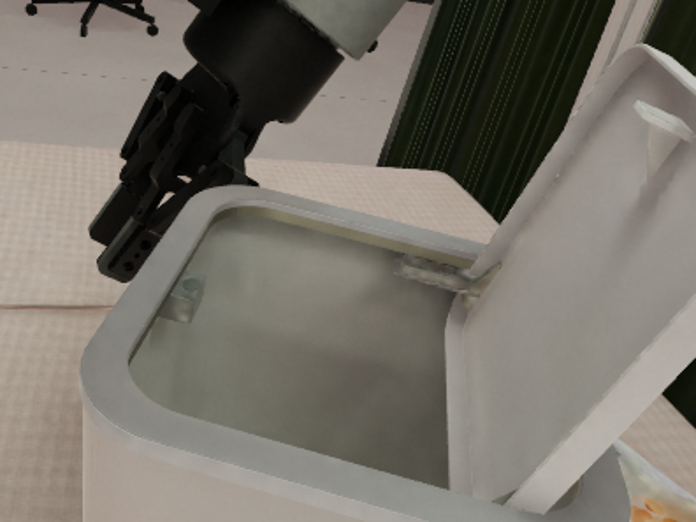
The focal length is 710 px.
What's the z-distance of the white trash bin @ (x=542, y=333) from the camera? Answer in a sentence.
The estimated depth of the white trash bin @ (x=542, y=333) from the camera is 20.9 cm.
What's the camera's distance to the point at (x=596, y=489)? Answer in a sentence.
The distance from the camera to the point at (x=596, y=489) comes out to 18.2 cm.
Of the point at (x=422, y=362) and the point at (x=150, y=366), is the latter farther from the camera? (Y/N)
N.
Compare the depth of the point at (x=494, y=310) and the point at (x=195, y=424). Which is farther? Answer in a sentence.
For the point at (x=494, y=310) versus the point at (x=195, y=424), the deeper object is the point at (x=494, y=310).
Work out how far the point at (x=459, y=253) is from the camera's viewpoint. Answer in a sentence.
In camera coordinates, the point at (x=459, y=253) has a depth of 27.3 cm.
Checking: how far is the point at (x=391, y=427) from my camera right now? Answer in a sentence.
Measured from the camera, the point at (x=391, y=427) is 32.8 cm away.
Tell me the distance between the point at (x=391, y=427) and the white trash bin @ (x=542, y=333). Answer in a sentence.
The white trash bin @ (x=542, y=333) lies at a distance from the point at (x=391, y=427) of about 13.6 cm.
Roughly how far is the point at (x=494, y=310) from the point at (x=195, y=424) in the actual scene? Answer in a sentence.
Measured in 3D, the distance from the point at (x=494, y=310) to the point at (x=195, y=424) is 12.4 cm.
